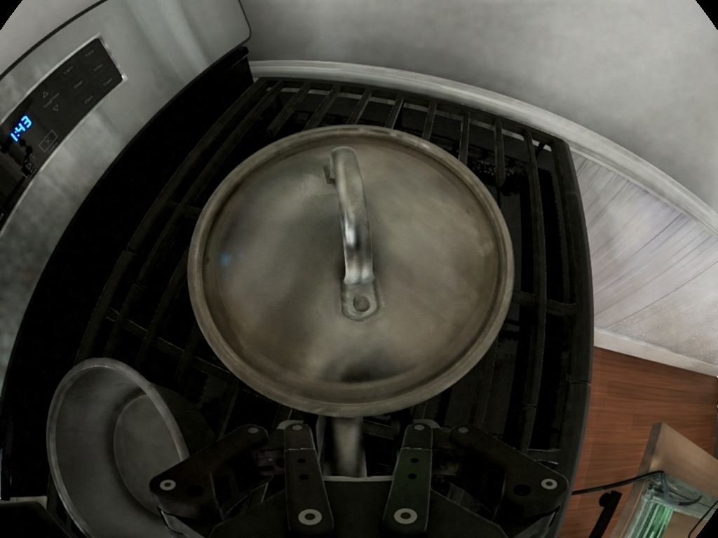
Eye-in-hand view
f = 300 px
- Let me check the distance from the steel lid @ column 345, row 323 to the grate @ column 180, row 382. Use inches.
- 7.2 in
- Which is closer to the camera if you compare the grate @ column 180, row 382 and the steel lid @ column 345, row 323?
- the steel lid
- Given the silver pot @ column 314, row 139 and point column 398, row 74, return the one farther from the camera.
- point column 398, row 74
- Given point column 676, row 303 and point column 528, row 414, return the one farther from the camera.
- point column 676, row 303
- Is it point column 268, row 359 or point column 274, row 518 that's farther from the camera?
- point column 268, row 359
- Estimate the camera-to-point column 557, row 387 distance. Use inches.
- 9.8 in
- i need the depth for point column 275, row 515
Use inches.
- 2.5 in
